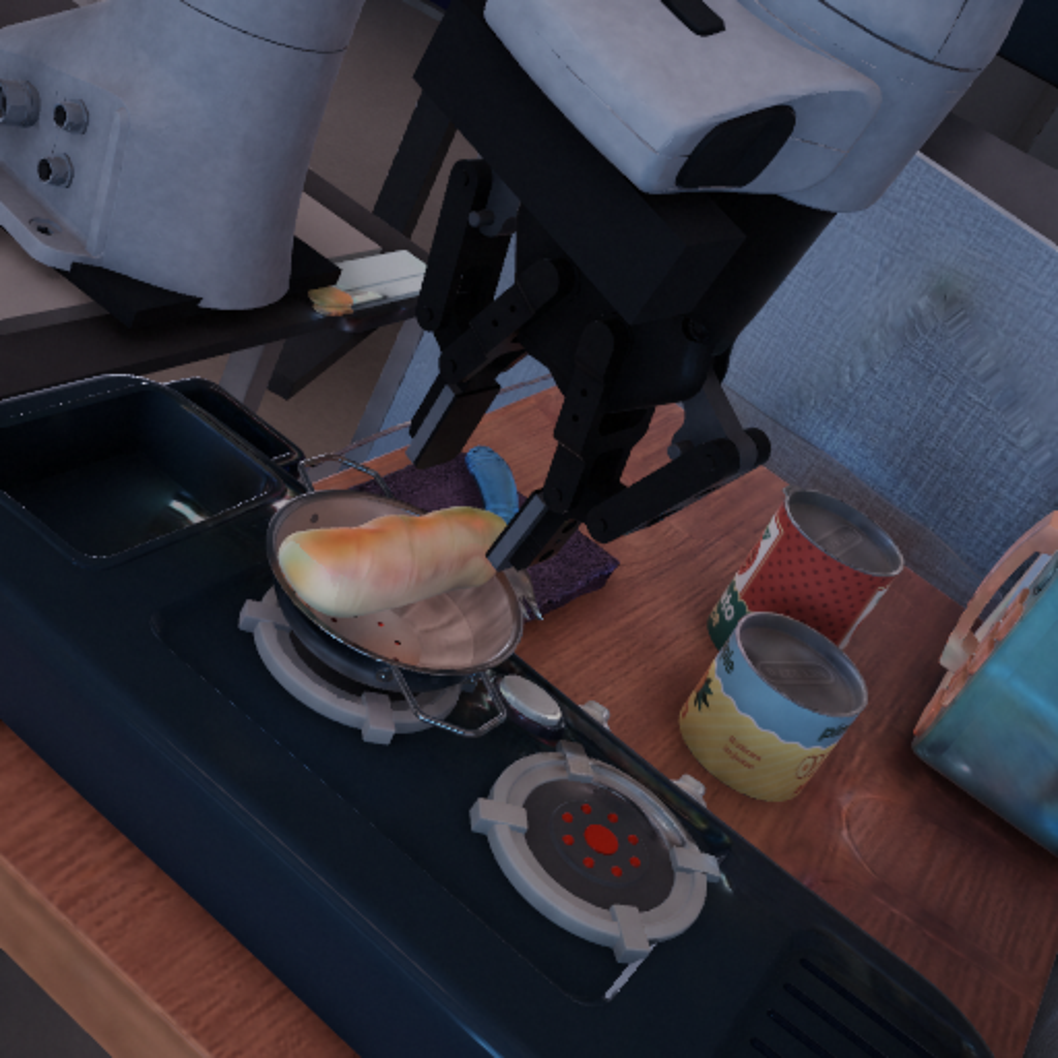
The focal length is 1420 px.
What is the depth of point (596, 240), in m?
0.335
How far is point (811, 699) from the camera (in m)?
0.616
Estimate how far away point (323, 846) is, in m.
0.432
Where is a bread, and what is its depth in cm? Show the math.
Pixel: (308, 563)
Edges: (387, 516), (403, 605)
Size in the image = √((403 − 387)² + (605 − 516)²) = 90 px
Real size ≈ 3.1 cm
Depth = focal length × real size ÷ size in the image = 1420 × 3.1 ÷ 90 = 48.9 cm
